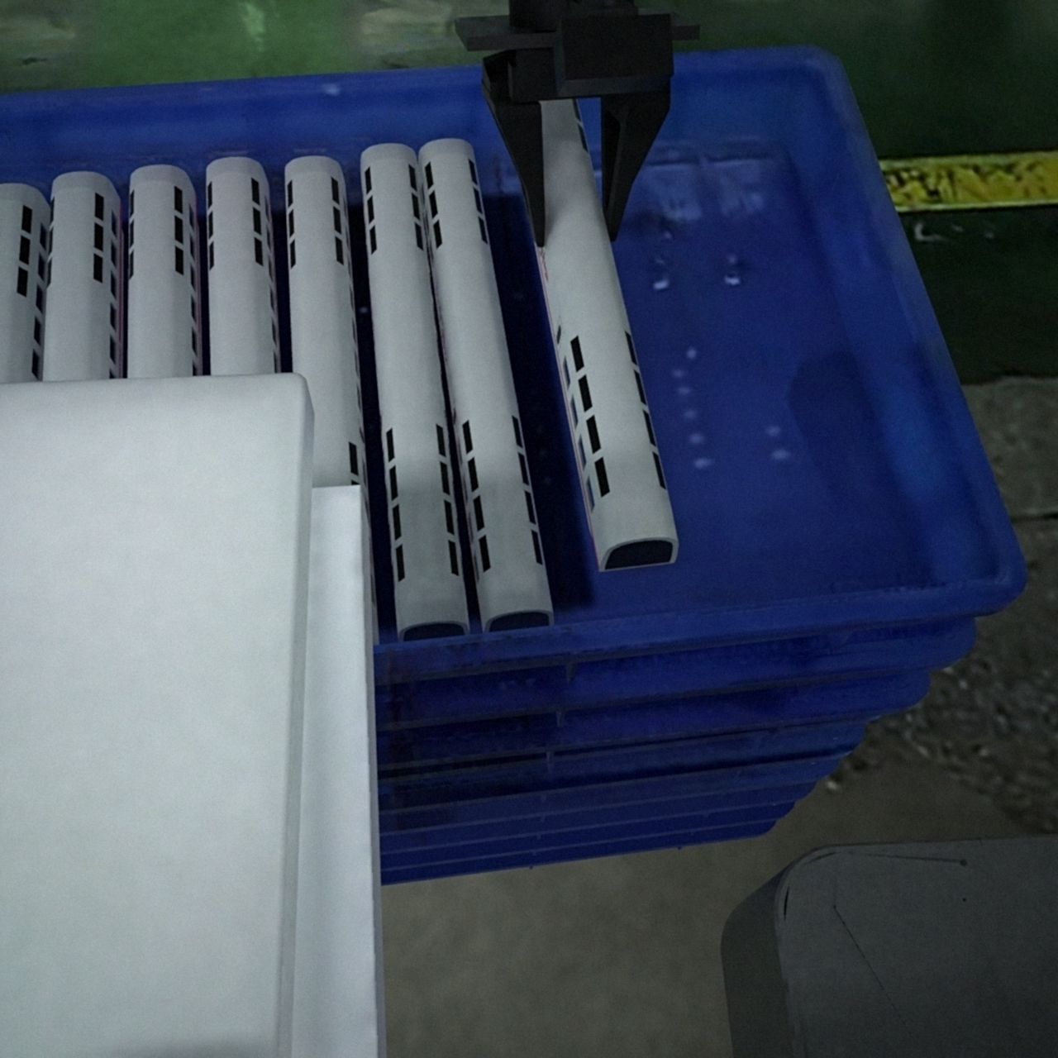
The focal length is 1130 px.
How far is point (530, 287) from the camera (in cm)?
65.3
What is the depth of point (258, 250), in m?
0.62
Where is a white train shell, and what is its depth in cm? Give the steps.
Position in the image: (465, 271)
Edge pixels: (448, 389), (513, 380)
Size in the image = sqrt((513 - 448)^2 + (389 - 380)^2) = 66 px
True size ≈ 3.6 cm
Distance = focal length * true size / size in the image = 1130 * 3.6 / 66 = 61.6 cm
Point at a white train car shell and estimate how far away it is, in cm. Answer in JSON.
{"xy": [569, 278], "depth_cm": 53.4}
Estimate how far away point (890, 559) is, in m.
0.58
